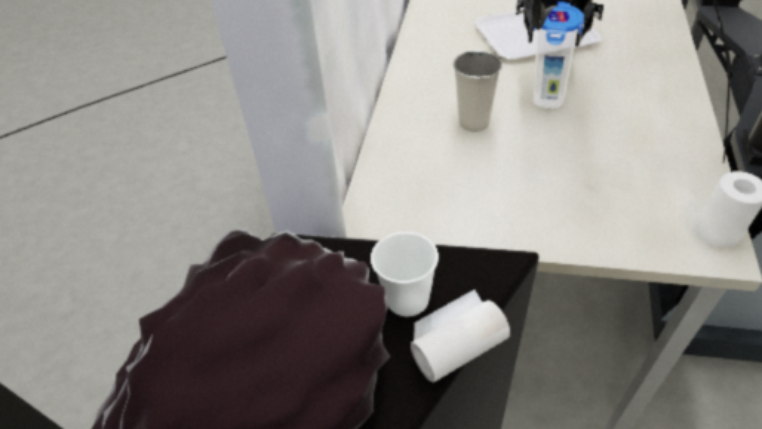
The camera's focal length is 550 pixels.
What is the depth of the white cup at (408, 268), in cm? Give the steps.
True size: about 10.0 cm
Edges: (394, 233), (425, 308)
Apparent size = sqrt((425 - 394)^2 + (308 - 233)^2) = 81 px
Depth = focal length * true size / apparent size = 550 * 10.0 / 81 = 67.9 cm
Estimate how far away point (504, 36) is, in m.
1.272
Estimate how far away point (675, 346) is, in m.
1.061
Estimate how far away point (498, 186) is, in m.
0.970
